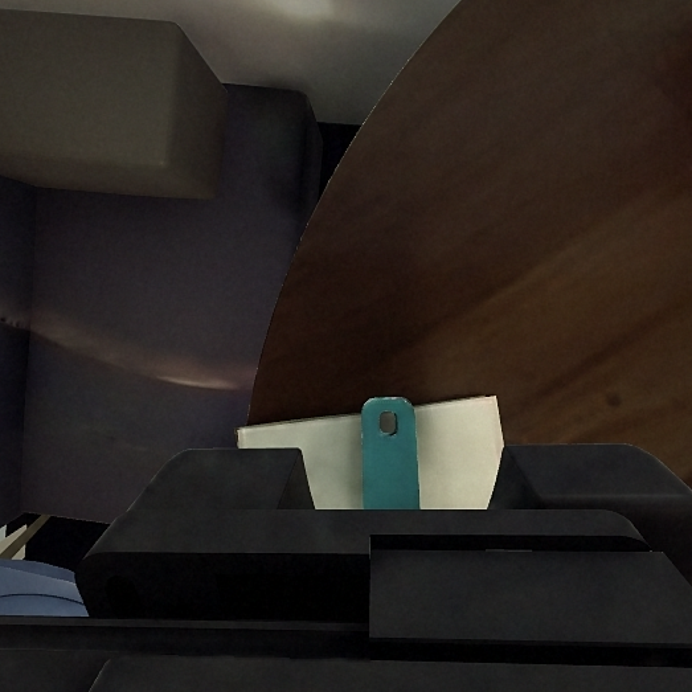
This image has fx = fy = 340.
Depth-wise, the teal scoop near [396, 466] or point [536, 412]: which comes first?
the teal scoop near [396, 466]
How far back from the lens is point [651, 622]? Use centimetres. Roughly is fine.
3 centimetres
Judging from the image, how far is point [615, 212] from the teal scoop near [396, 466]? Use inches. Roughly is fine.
6 inches
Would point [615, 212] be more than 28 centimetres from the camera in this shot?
no
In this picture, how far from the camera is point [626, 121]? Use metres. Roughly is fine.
0.13 metres
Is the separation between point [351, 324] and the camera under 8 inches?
yes
